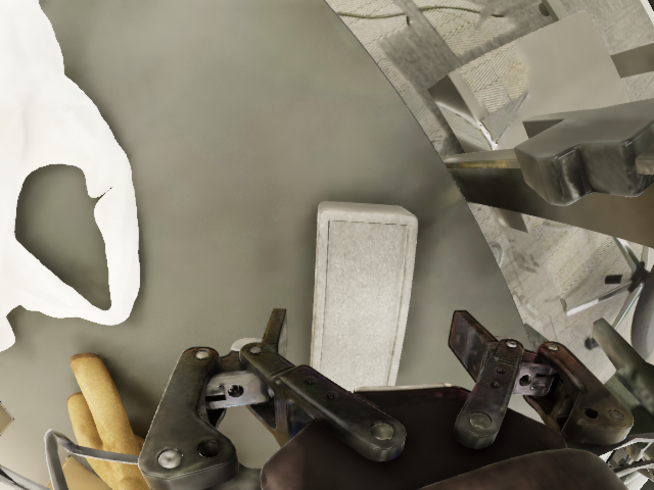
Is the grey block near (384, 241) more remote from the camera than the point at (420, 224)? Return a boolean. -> false
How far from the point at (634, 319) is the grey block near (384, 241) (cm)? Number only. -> 183.7
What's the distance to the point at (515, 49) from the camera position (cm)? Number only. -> 57.6
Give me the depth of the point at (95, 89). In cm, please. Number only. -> 15.7
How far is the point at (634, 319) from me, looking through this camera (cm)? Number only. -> 107.1
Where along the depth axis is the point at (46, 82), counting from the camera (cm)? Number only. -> 12.3
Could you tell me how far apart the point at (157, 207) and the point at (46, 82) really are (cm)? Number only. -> 11.5
